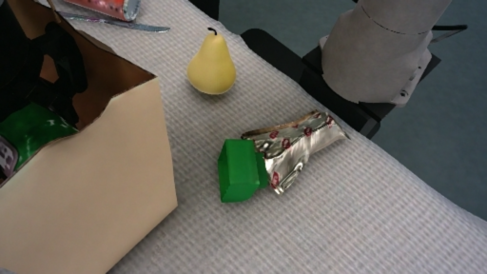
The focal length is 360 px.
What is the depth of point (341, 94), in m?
0.59
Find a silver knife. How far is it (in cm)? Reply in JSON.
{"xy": [132, 26], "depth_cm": 62.5}
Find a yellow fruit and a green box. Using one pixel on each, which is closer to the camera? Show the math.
Yellow fruit: at (210, 77), depth ≈ 51.8 cm
Green box: at (243, 178), depth ≈ 43.5 cm
Depths: 43.5 < 51.8
Answer: green box
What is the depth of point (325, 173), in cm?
52.0
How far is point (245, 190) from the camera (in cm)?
45.0
